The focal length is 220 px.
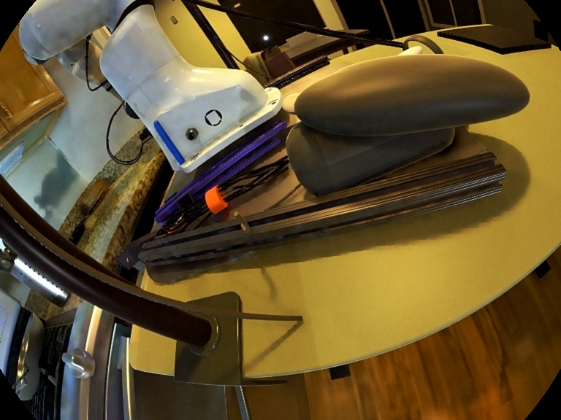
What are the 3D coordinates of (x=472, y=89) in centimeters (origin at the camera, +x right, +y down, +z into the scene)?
(11.4, -7.1, 8.2)

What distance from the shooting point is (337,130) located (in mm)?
130

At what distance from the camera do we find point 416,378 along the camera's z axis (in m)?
0.581

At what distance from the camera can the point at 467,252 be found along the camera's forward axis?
117mm

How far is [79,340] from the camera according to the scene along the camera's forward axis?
0.639 ft

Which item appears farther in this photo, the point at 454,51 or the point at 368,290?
the point at 454,51

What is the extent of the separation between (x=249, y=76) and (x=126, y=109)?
19.88 inches

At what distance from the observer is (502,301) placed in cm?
54.8

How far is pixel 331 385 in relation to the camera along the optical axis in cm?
72.4

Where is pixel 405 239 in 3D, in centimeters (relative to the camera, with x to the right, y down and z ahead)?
(9.6, 2.3, 15.1)

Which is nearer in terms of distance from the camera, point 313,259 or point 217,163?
point 313,259

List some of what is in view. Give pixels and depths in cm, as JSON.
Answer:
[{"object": "stove grate", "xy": [63, 332], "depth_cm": 23.6}]

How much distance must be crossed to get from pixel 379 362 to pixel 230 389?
0.643 m

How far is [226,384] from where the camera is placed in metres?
0.130

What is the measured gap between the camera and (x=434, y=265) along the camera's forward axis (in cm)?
12.7

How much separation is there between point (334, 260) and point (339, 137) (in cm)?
9.4

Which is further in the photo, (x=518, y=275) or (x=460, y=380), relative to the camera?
(x=460, y=380)

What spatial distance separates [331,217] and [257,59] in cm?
136.0
